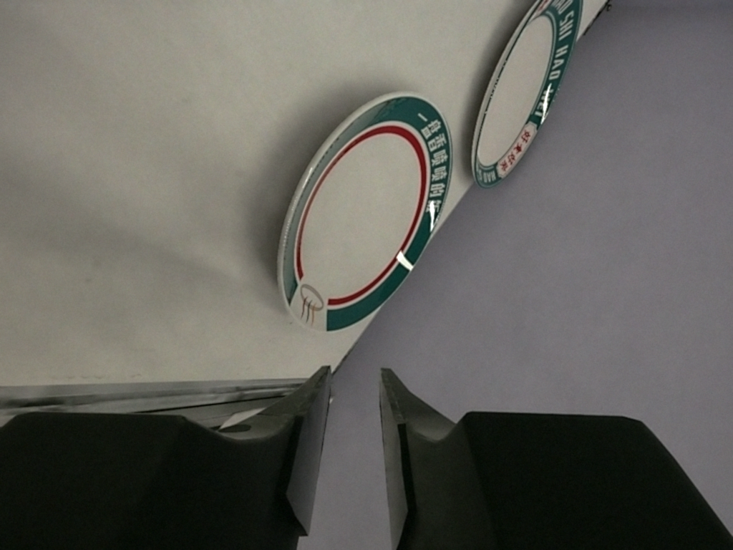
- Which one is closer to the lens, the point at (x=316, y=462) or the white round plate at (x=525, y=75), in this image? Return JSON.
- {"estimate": "point at (x=316, y=462)"}
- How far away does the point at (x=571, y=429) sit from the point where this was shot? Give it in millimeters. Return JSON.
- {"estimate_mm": 30}
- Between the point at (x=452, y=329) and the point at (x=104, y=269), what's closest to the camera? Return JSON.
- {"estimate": "point at (x=104, y=269)"}
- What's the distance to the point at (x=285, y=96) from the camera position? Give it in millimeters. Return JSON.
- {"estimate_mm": 154}
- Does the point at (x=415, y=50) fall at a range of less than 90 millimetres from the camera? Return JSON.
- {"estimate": false}
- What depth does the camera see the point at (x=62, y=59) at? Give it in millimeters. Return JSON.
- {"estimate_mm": 95}
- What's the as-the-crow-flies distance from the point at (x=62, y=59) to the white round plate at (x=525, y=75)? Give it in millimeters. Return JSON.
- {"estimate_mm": 404}
